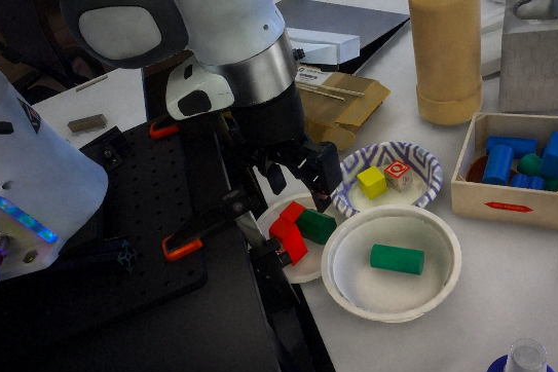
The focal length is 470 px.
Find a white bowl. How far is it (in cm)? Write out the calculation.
Pixel: (400, 304)
Endpoints: (320, 263), (462, 263)
Apparent size = 462 − 320 = 142 px
Physical size ≈ 15.4 cm
Distance from the camera = focal length × physical size / apparent size = 470 × 15.4 / 142 = 51.0 cm
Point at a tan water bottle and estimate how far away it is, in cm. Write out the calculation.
Pixel: (438, 95)
Endpoints: (415, 63), (480, 61)
Apparent size = √((480 − 415)² + (63 − 61)²) = 65 px
Physical size ≈ 8.8 cm
Distance from the camera = focal length × physical size / apparent size = 470 × 8.8 / 65 = 63.6 cm
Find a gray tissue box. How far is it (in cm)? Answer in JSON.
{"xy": [556, 34], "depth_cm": 59.7}
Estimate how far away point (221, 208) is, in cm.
47.0
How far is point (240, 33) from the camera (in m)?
0.394
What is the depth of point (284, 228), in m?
0.595
